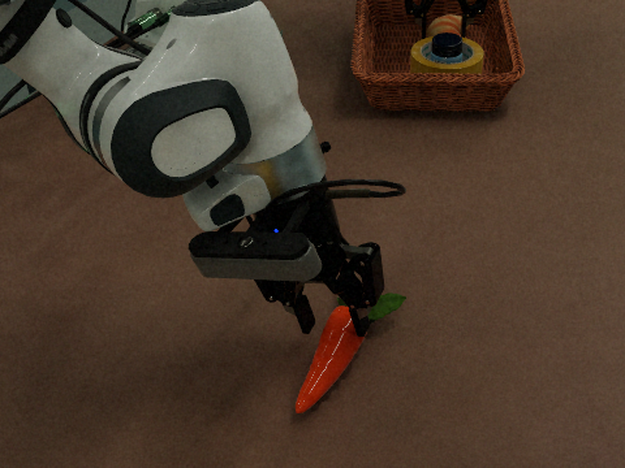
In camera coordinates, the spot at pixel 293,245 has a depth of 71 cm.
The picture puts the spot at pixel 107,371 at a depth of 89 cm.
Of the orange carrot at pixel 339,343 and the spot at pixel 576,183, the one sitting further away is the spot at pixel 576,183.
In this image, the depth of the spot at pixel 353,453 is roughly 80 cm.
The camera sees the spot at pixel 460,382 at a depth of 86 cm.
The distance between the lens and the spot at pixel 500,294 is 96 cm.
Measured from the camera, the spot at pixel 168,308 is 96 cm away.
